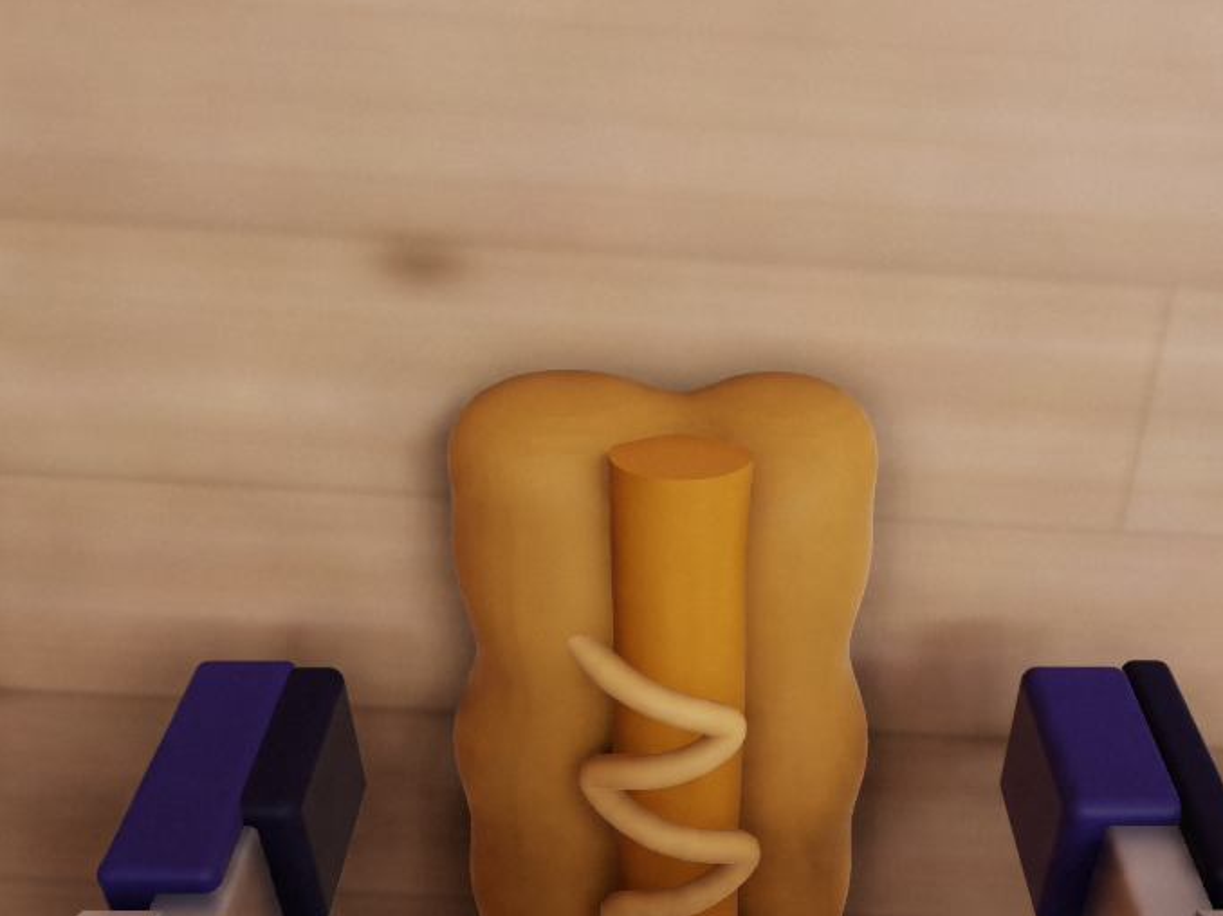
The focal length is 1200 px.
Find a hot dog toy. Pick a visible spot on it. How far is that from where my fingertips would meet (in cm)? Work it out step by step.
Where the fingertips would meet: at (683, 721), depth ~ 14.5 cm
Hot dog toy: at (641, 788), depth ~ 13.8 cm
Forward = object depth - fingertip depth = 13.8 - 14.5 = -0.7 cm
Right of the fingertips ~ -0.5 cm
Down from the fingertips ~ 0.6 cm
Straight-line distance = sqrt(forward**2 + right**2 + down**2) = sqrt((-0.7)**2 + (-0.5)**2 + 0.6**2) = 1.0 cm
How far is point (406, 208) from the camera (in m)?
0.141
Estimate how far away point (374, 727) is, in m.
0.168
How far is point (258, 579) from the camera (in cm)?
15.9
